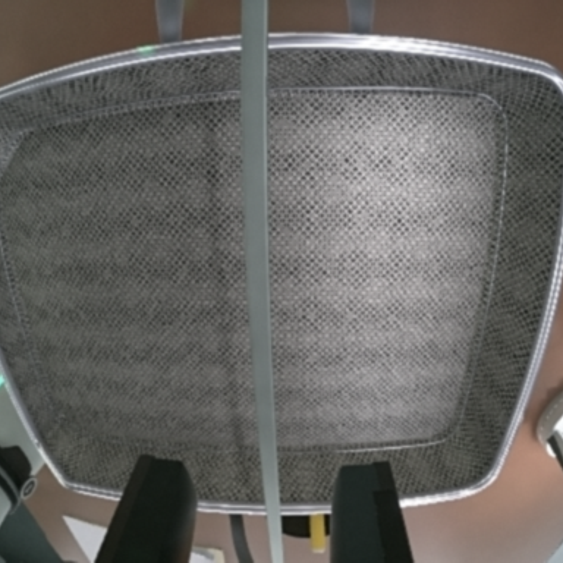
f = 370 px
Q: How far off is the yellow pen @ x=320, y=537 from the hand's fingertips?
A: Estimated at 32 cm.
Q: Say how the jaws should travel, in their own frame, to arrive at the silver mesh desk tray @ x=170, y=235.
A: The fingertips will meet the silver mesh desk tray @ x=170, y=235 after a gripper-frame move of 6 cm left, 4 cm up and 13 cm forward.
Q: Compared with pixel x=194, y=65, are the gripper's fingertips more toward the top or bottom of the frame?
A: The gripper's fingertips are nearer the bottom of the frame than pixel x=194, y=65.
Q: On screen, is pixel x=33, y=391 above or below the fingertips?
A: In the shot, pixel x=33, y=391 is above the fingertips.
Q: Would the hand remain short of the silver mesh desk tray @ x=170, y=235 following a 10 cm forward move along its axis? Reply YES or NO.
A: YES
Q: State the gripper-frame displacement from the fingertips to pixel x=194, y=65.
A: About 4 cm left, 13 cm up and 10 cm forward.
